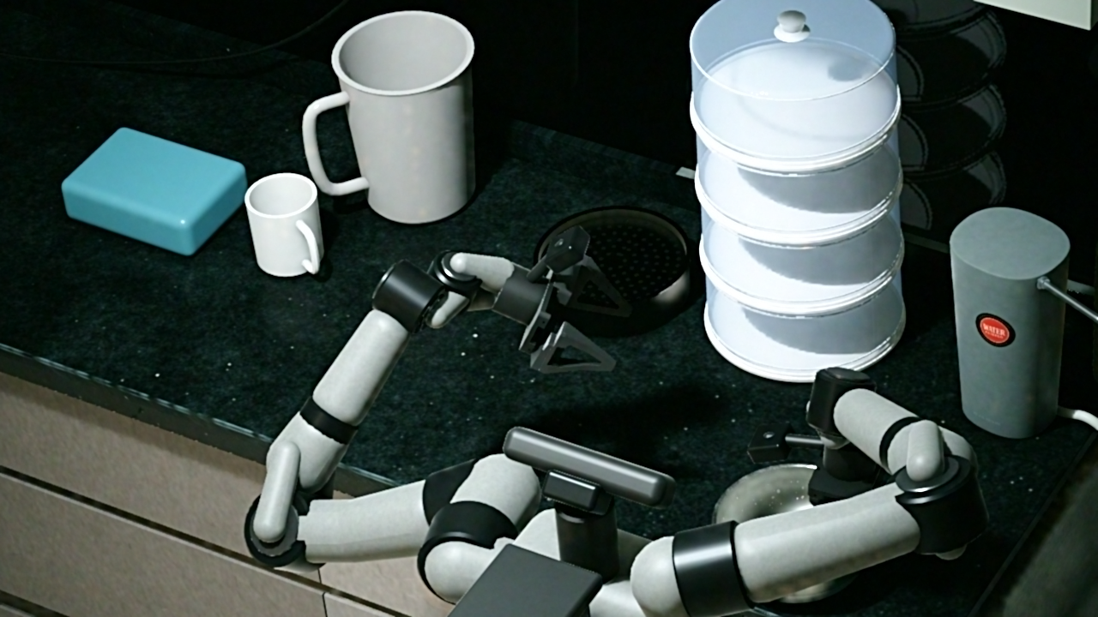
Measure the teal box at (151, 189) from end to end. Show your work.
True span ≈ 20.8 cm
Opposite edges: (79, 166), (232, 216)
Span in the image = √((232 - 79)² + (216 - 166)²) = 161 px
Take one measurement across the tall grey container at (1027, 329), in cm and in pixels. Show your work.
True span ≈ 27.0 cm
Opposite edges: (1018, 209), (1035, 435)
Span in the image = √((1035 - 1018)² + (435 - 209)²) = 227 px
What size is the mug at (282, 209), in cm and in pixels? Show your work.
True span ≈ 12.9 cm
Opposite edges: (278, 173), (291, 276)
Span in the image = √((291 - 278)² + (276 - 173)²) = 104 px
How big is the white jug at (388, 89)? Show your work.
True span ≈ 25.7 cm
Opposite edges: (388, 13), (389, 219)
Span in the image = √((389 - 388)² + (219 - 13)²) = 206 px
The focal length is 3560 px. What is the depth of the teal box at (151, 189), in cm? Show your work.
Distance from the camera = focal length · true span / span in the image = 3560 · 20.8 / 161 = 459.9 cm
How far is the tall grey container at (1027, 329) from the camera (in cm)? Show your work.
Distance from the camera = focal length · true span / span in the image = 3560 · 27.0 / 227 = 423.4 cm
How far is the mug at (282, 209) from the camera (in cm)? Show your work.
Distance from the camera = focal length · true span / span in the image = 3560 · 12.9 / 104 = 441.6 cm
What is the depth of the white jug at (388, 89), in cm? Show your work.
Distance from the camera = focal length · true span / span in the image = 3560 · 25.7 / 206 = 444.1 cm
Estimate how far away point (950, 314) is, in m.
4.27
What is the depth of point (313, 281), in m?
4.41
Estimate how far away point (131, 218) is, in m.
4.47
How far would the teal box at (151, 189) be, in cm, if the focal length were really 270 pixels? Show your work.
Distance from the camera = focal length · true span / span in the image = 270 · 20.8 / 161 = 34.9 cm
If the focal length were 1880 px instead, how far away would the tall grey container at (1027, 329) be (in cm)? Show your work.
Distance from the camera = focal length · true span / span in the image = 1880 · 27.0 / 227 = 223.6 cm
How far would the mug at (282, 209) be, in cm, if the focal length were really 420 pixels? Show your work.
Distance from the camera = focal length · true span / span in the image = 420 · 12.9 / 104 = 52.1 cm
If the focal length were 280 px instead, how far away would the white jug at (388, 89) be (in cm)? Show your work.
Distance from the camera = focal length · true span / span in the image = 280 · 25.7 / 206 = 34.9 cm
